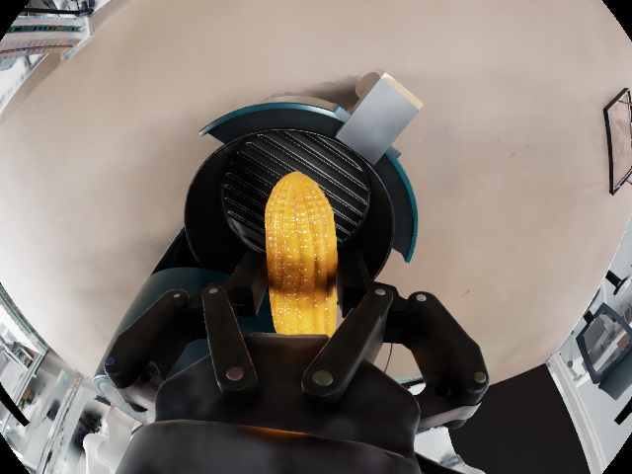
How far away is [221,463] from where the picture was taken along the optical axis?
0.025 meters

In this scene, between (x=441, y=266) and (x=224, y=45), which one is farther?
(x=441, y=266)

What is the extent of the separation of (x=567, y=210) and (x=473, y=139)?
29.1cm

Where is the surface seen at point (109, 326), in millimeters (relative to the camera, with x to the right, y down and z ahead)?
(-585, 253, 527)

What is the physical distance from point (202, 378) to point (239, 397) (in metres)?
0.016

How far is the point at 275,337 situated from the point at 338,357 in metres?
0.028

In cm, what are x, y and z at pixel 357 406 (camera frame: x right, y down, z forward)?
(1.2, 4.7, 6.0)

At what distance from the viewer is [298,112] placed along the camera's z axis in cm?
15.6

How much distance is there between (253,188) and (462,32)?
0.323 meters

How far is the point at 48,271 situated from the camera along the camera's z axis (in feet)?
1.412

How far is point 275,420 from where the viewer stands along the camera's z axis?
0.184ft

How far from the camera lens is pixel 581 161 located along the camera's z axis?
0.880 feet

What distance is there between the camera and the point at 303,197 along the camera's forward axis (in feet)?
0.405

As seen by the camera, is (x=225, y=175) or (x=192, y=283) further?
(x=225, y=175)

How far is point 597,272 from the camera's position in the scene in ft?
1.354

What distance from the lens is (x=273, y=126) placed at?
16.4 cm

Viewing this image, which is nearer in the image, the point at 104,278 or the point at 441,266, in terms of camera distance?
the point at 441,266

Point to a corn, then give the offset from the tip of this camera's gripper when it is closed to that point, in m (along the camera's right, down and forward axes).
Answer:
(299,203), offset (0.001, -0.034, -0.053)
